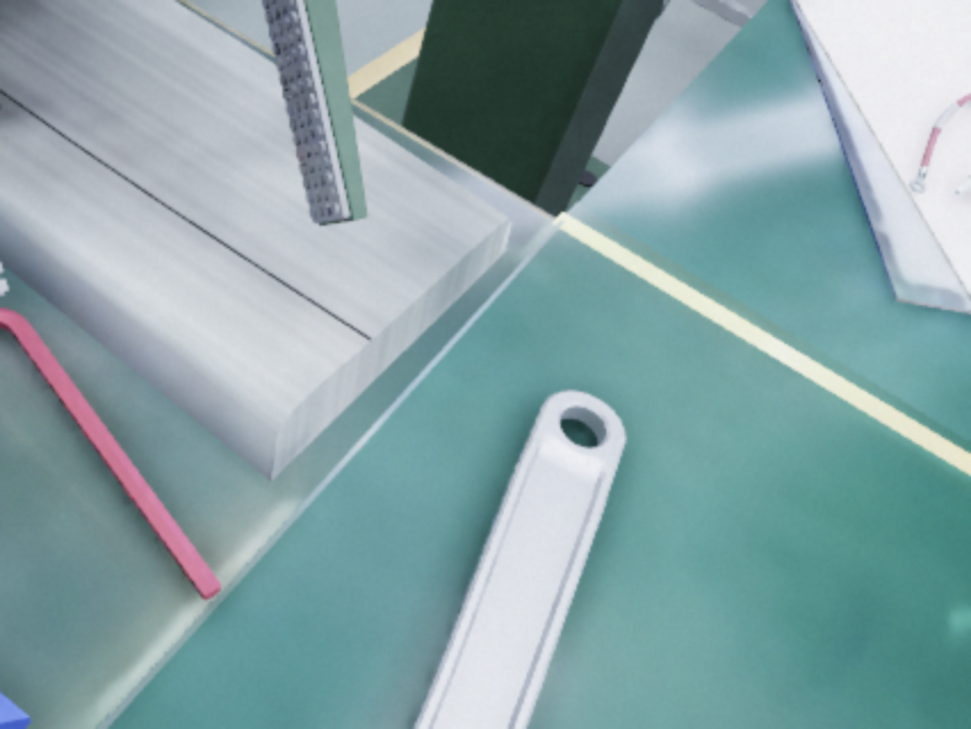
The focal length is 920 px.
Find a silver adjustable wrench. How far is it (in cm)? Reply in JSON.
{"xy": [488, 680], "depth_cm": 24.5}
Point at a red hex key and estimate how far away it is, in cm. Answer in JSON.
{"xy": [58, 381], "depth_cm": 28.1}
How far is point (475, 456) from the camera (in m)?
0.302
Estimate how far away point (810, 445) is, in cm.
33.3
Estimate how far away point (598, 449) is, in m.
0.298
